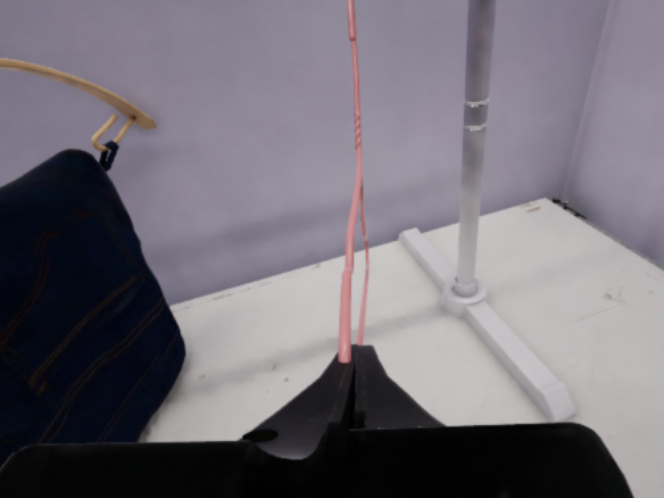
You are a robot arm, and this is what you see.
[request] What depth would a depth sensor at the camera report for the pink hanger at (349, 264)? Reply in plain English.
[reply] Its depth is about 18.0 cm.
[request] What is the distance between the camera and the beige hanger at (66, 78)? Reply in plain English.
[reply] Its depth is about 38.7 cm.
[request] Check whether pixel (174, 198) lies at a greater depth than the clothes rack at (509, 354). (Y/N)
[reply] Y.
[request] For the log: distance between pixel (174, 198) and the beige hanger at (66, 78)? Reply in plain English.
[reply] It's about 20.2 cm.
[request] Is pixel (424, 12) nearer to the camera than pixel (23, 43), or the other way round? Reply in plain English.
[reply] Pixel (23, 43).
[request] Find the distance between pixel (496, 289) and the camera. Reply in plain English.
[reply] 52.9 cm, roughly.
[request] Tell me how far it is between the pink hanger at (349, 264) and the clothes rack at (509, 354). Reply in plain English.
[reply] Somewhere around 32.0 cm.
